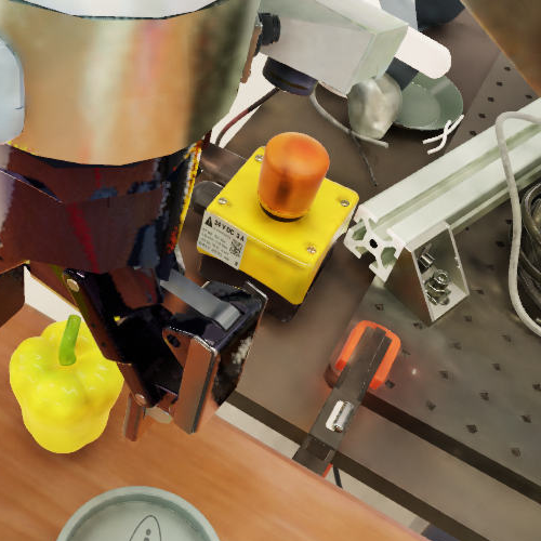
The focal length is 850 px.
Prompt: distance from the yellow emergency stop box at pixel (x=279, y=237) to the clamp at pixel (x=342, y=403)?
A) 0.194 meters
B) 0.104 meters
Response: B

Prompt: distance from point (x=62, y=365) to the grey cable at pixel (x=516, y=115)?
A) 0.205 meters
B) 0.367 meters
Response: B

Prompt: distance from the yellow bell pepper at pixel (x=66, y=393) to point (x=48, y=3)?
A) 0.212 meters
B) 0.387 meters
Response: A

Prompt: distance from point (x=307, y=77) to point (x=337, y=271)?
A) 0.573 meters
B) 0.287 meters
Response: B

